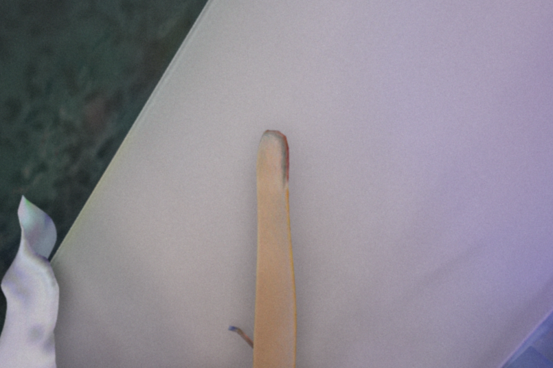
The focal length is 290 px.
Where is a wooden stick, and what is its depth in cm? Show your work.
Location: (270, 257)
Edges: (256, 271), (293, 271)
Apparent size = 293 − 256 = 37 px
Actual size ≈ 1.7 cm
Depth = focal length × actual size ÷ apparent size = 290 × 1.7 ÷ 37 = 13.3 cm
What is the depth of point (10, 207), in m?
0.199
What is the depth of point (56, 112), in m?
0.189
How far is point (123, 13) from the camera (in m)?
0.180
